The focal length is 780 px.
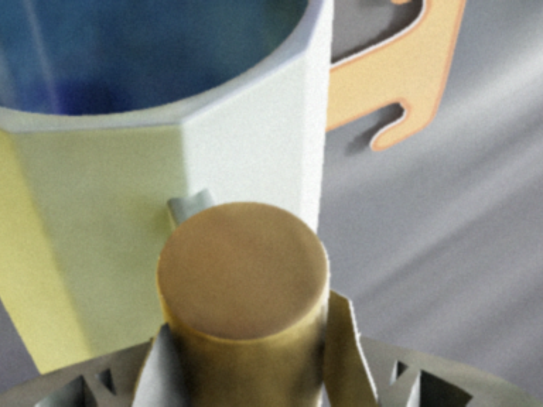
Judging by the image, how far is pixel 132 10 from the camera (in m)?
0.193

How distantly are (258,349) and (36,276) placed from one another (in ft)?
0.236

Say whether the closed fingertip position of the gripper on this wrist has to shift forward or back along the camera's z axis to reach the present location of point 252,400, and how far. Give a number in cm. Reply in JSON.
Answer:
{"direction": "back", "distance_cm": 2.2}

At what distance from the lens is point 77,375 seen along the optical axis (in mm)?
96

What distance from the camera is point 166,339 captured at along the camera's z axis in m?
0.099

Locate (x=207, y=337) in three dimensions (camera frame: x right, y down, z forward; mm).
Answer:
(-8, 16, 95)

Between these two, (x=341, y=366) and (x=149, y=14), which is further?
(x=149, y=14)

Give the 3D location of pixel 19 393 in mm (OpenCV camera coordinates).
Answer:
(-29, 22, 89)

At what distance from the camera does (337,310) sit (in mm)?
109

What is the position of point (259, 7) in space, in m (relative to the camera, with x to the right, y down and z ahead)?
(-0.003, -0.045, 0.179)

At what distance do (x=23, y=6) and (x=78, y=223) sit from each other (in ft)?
0.228

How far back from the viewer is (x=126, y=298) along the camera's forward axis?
0.503ft

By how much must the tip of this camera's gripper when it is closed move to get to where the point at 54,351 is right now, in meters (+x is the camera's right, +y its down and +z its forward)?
(-0.046, 0.016, 0.054)

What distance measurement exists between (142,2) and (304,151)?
0.229 ft

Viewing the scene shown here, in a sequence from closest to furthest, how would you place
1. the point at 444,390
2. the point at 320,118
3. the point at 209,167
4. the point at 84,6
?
the point at 444,390, the point at 209,167, the point at 320,118, the point at 84,6

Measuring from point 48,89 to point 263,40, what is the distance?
0.057 m

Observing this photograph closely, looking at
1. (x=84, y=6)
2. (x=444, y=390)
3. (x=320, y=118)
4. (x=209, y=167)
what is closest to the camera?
(x=444, y=390)

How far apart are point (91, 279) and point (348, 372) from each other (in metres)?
0.063

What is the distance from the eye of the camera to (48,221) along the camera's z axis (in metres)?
0.134

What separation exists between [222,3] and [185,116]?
0.248 ft

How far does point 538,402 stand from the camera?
8.3 centimetres

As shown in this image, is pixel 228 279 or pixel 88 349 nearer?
pixel 228 279

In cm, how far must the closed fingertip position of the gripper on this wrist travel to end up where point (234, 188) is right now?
2.4

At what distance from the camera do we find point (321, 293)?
0.099m

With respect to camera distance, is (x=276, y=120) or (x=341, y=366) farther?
(x=276, y=120)

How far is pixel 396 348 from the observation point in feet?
0.344

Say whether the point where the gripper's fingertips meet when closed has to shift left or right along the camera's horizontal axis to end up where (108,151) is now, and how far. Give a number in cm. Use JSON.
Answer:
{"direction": "left", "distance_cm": 2.1}
